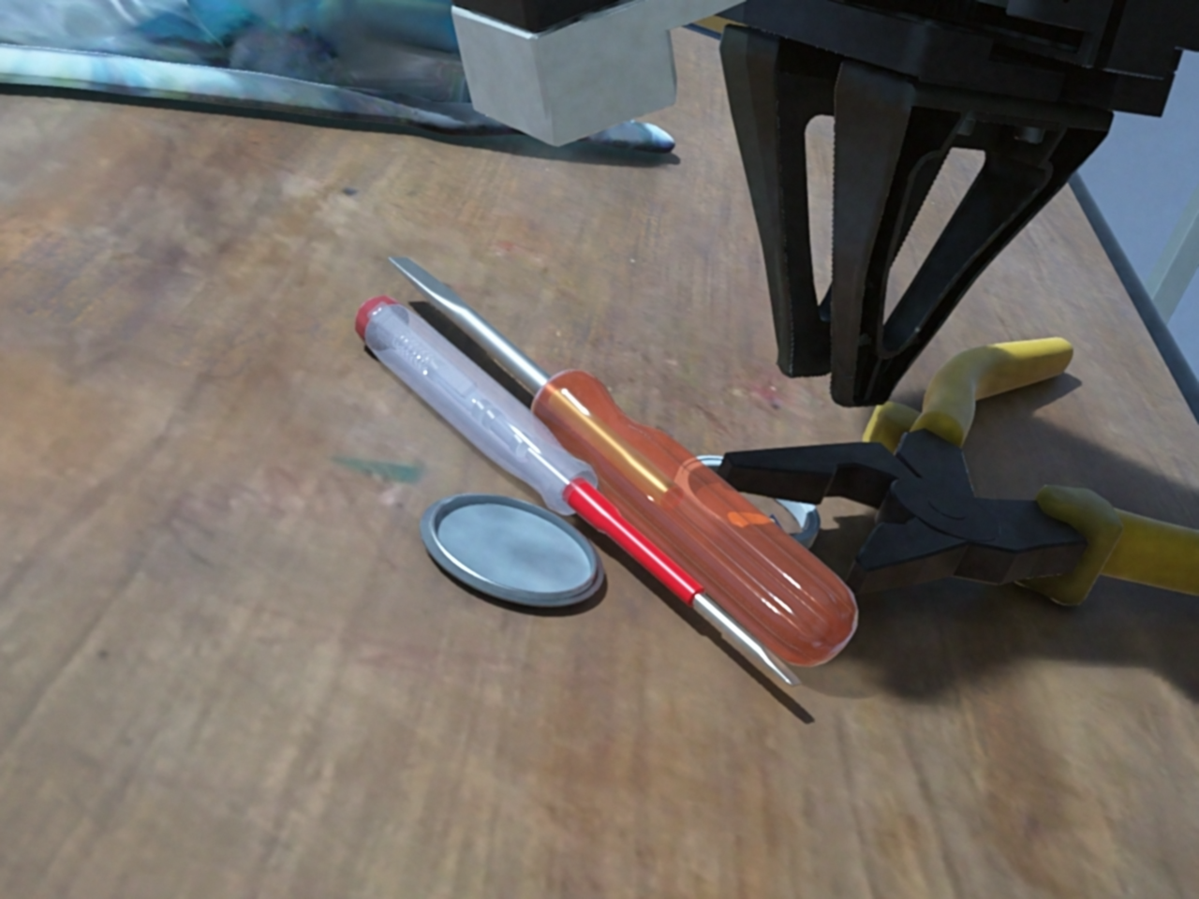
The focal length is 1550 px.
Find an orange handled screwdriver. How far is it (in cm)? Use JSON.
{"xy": [639, 481], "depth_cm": 32.7}
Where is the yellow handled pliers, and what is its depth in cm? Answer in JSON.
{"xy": [961, 542], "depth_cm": 33.2}
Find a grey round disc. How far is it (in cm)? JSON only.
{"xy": [516, 568], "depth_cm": 30.4}
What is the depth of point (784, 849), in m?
0.258
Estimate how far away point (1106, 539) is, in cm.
36.0
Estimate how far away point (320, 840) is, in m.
0.226
